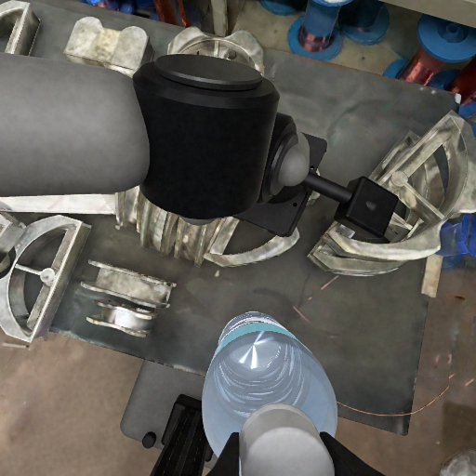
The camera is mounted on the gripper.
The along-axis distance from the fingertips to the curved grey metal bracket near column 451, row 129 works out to 22.8 centimetres.
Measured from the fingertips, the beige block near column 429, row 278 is 33.7 centimetres away.
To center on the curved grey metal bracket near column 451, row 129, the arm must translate right.
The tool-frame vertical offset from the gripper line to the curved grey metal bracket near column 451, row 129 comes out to 17.5 centimetres up.
